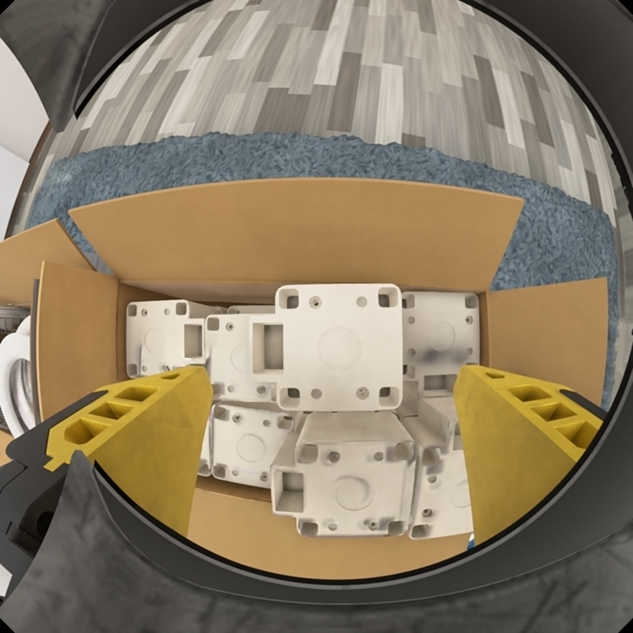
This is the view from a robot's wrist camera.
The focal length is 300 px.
Based on this photo, what's the distance between the spot at pixel 345,124 and the white plastic socket box at 322,364?
[1] 26.1 in [2] 40.3 in [3] 62.1 in
-> 1
Check which of the spot at pixel 227,463 and the spot at pixel 12,216 is farther from the camera.
[1] the spot at pixel 227,463 [2] the spot at pixel 12,216
-> 2
Determine whether the spot at pixel 140,150 is positioned at a distance of less than 10 in from the camera.
[1] Yes [2] No
-> 2
Depth reading at the white plastic socket box at 322,364?
[1] 11.4 in [2] 5.5 in [3] 23.3 in [4] 2.7 in
-> 2
Checking: how far is the spot at pixel 99,179 from the spot at pixel 227,463?
[1] 16.5 in [2] 33.4 in
-> 2
If I'm looking through this camera, how far away is the spot at pixel 346,117?
[1] 2.7 in [2] 5.5 in [3] 23.8 in [4] 11.5 in
-> 3
